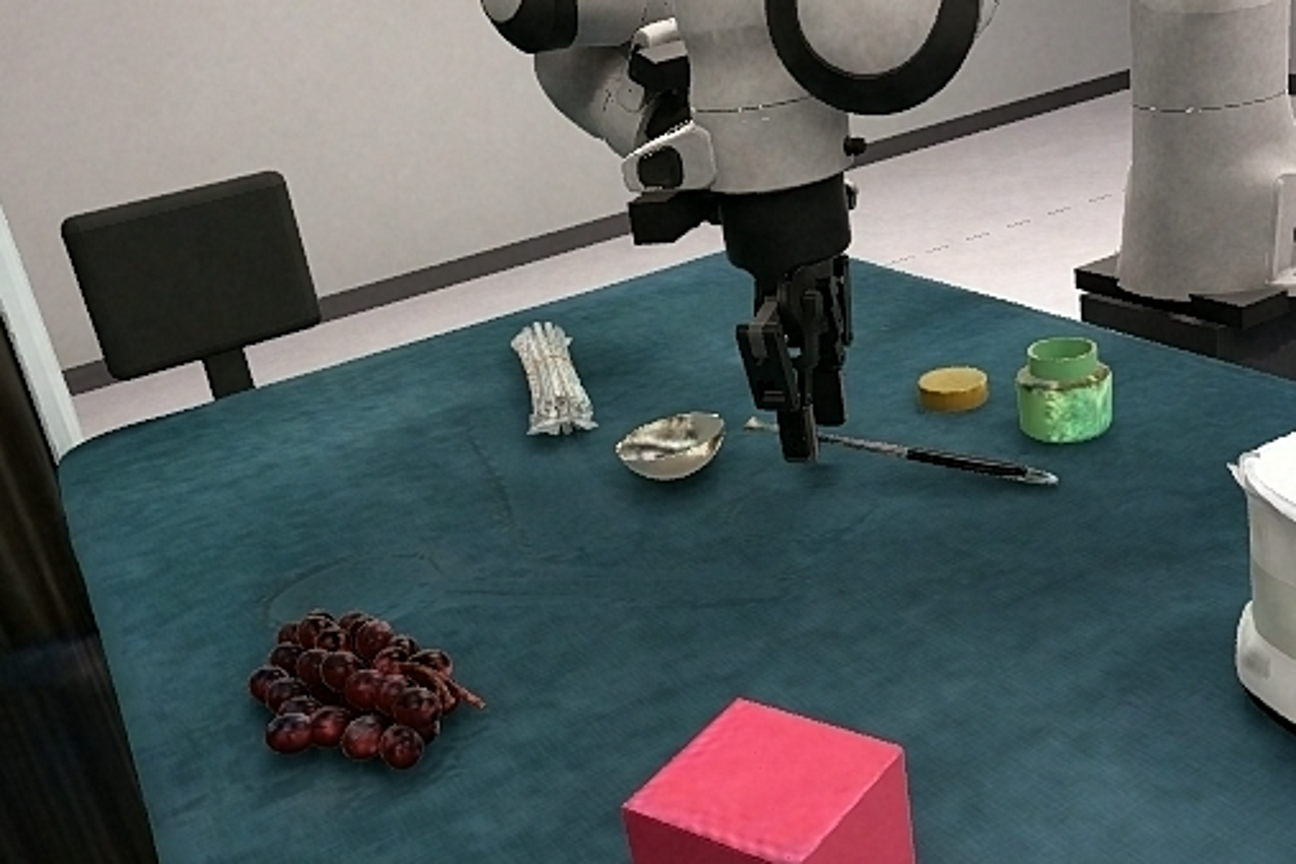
Operator: Teleop here, how wide is the green jar at (x=1062, y=412) so I can set the jaws?
[A] 5.6 centimetres [B] 11.0 centimetres
Robot: [A] 5.6 centimetres
Operator: How far into the scene is the green jar at (x=1062, y=412), counting from the camera?
[A] 81.7 centimetres [B] 177.6 centimetres [C] 386.2 centimetres
Robot: [A] 81.7 centimetres
Operator: Can you estimate how far the chair at (x=164, y=272) is from the green jar at (x=1062, y=412)?
[A] 113.3 centimetres [B] 66.8 centimetres
Robot: [A] 113.3 centimetres
